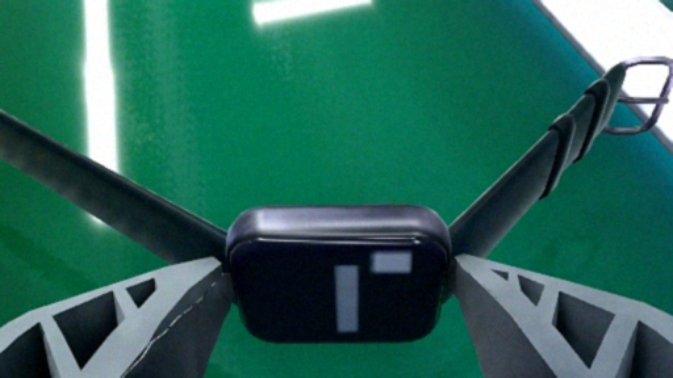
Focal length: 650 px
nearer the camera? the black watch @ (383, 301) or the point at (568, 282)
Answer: I'd say the point at (568, 282).
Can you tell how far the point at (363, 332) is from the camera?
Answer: Depth: 13.2 centimetres.
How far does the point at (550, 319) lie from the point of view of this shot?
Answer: It's about 8.5 centimetres away.
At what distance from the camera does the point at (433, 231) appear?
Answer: That's 11.4 centimetres.
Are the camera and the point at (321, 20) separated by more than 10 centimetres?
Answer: yes
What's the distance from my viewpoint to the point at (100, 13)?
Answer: Approximately 26.2 centimetres.
